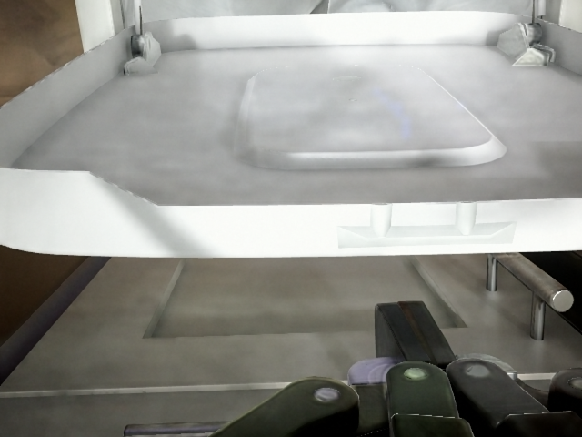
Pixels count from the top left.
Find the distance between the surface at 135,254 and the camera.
~157 millimeters
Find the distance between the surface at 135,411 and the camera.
~274 millimeters
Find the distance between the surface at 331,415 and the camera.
~109 millimeters
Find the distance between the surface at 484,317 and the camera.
~361 millimeters
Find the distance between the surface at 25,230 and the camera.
~158 millimeters
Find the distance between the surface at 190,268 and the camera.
~491 millimeters
